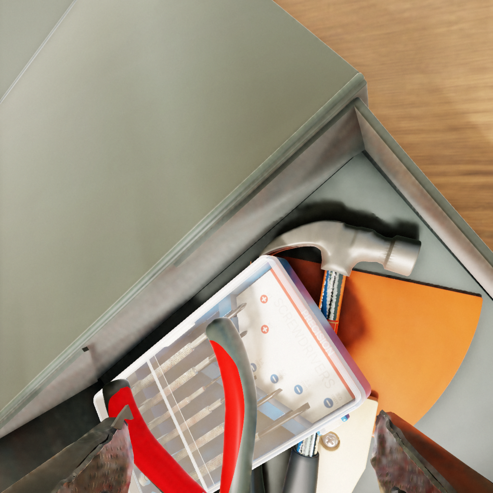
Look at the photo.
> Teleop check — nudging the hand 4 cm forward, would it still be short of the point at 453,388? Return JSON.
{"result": true}
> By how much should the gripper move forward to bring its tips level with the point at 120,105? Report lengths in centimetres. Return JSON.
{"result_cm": 9.8}
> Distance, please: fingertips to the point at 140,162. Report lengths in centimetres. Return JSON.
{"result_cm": 10.0}
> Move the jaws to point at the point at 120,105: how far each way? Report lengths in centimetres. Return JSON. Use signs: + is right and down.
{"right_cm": -5.4, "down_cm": -7.6}
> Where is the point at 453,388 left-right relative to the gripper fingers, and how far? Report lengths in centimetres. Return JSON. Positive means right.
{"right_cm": 8.9}
